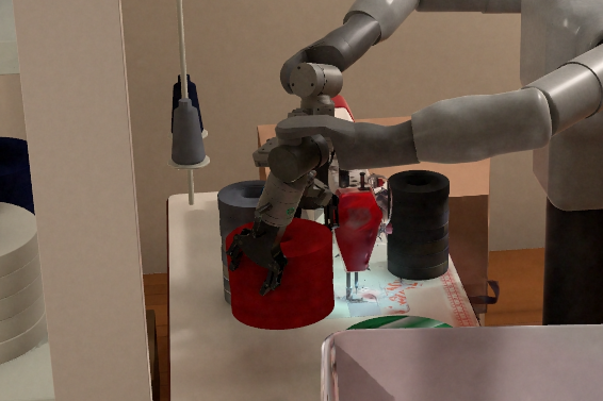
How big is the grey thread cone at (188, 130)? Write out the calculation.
Physical size: about 13.1 cm
Opposite edges: (188, 98), (188, 164)
Apparent size = 164 - 98 = 66 px
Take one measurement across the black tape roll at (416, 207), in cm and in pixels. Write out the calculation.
Physical size: about 20.4 cm
Opposite edges: (418, 170), (418, 280)
Apparent size = 280 - 170 = 110 px
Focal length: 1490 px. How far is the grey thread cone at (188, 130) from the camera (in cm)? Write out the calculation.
Distance = focal length * physical size / apparent size = 1490 * 13.1 / 66 = 295.7 cm
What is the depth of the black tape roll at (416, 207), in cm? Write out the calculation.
Distance = focal length * physical size / apparent size = 1490 * 20.4 / 110 = 276.3 cm
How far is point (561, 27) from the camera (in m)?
2.410
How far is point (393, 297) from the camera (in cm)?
266.4
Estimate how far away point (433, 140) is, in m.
2.101
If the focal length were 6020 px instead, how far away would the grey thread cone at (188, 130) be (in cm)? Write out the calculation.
Distance = focal length * physical size / apparent size = 6020 * 13.1 / 66 = 1194.9 cm
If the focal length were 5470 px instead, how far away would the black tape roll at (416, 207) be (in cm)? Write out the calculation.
Distance = focal length * physical size / apparent size = 5470 * 20.4 / 110 = 1014.4 cm
